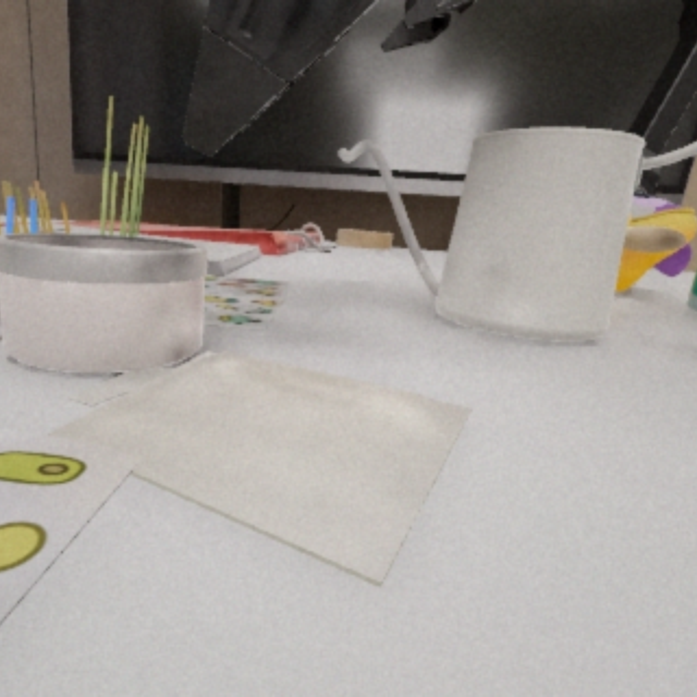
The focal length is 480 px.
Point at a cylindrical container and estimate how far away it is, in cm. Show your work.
Position in the image: (569, 199)
Edge pixels: (564, 128), (573, 341)
Apparent size = √((573 - 564)² + (341 - 128)²) = 213 px
True size ≈ 8.9 cm
Distance from the camera = focal length · true size / apparent size = 480 · 8.9 / 213 = 20.1 cm
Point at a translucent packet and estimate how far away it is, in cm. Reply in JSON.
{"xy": [373, 482], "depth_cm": 8.2}
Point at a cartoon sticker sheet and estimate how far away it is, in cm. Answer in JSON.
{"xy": [242, 310], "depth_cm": 22.2}
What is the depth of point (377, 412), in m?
0.104
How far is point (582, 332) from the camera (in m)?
0.213
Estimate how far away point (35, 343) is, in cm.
12.8
